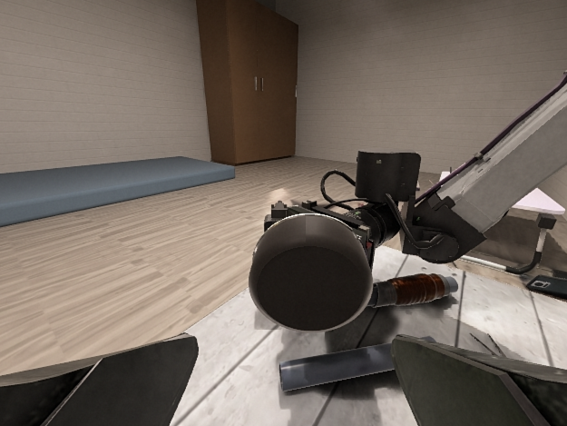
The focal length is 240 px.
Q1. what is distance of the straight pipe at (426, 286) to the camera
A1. 31.8 cm from the camera.

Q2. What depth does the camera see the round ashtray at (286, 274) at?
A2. That's 14.8 cm.

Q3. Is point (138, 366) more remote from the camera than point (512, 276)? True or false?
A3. False

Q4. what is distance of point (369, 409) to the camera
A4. Approximately 21.0 cm.

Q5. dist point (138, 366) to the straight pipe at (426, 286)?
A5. They're about 35.3 cm apart.

